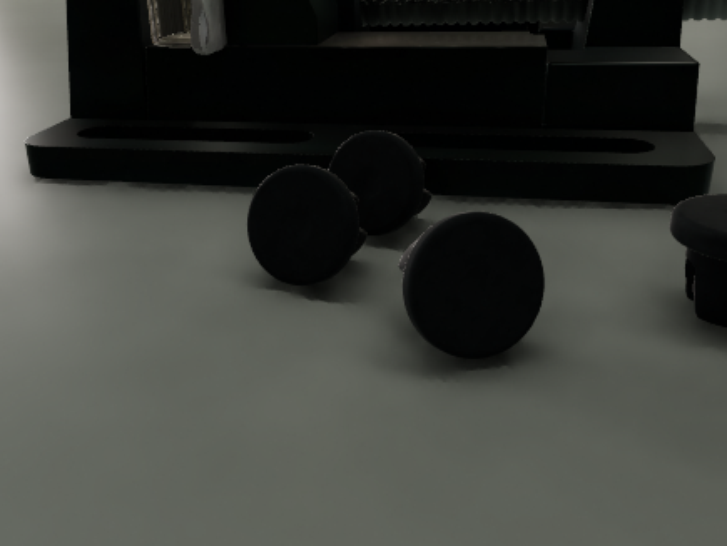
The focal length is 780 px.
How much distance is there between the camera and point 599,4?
19.1 centimetres

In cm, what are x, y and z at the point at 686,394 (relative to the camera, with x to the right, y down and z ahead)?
(3.8, 1.4, 9.6)

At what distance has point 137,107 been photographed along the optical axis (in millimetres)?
194

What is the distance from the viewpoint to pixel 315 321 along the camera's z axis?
0.372 feet

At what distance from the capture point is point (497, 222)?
0.100 m

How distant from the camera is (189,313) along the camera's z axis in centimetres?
11.6

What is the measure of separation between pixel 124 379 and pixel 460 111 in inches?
4.34

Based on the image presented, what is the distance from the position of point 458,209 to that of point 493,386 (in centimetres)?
6.4

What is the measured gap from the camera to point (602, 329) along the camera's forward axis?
11.1 centimetres

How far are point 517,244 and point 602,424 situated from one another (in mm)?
24

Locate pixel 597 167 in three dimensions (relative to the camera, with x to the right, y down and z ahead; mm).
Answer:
(45, -20, 154)

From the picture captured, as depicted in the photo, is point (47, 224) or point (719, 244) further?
point (47, 224)

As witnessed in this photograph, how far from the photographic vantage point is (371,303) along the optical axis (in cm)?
11.9

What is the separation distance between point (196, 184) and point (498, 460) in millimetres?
107

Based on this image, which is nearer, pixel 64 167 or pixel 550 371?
pixel 550 371

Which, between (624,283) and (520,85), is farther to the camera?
(520,85)

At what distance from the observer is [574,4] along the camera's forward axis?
201mm
